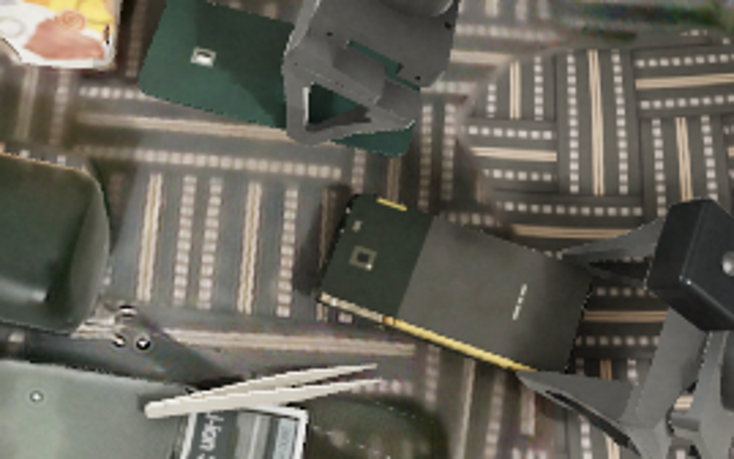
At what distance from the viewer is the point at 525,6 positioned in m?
0.637

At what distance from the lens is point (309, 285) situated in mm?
553

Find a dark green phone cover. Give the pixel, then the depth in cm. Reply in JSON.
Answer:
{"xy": [244, 80], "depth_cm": 52.4}

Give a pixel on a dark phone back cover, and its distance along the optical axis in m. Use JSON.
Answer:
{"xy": [522, 318], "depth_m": 0.521}

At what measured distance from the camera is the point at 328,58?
43.8 cm

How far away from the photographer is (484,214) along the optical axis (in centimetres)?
58.1

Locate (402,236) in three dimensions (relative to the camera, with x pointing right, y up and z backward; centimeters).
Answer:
(2.0, -0.4, -53.8)

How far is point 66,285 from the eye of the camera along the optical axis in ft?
1.492

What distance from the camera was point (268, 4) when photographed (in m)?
0.630

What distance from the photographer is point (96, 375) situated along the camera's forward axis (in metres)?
0.511

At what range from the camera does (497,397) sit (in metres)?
0.547
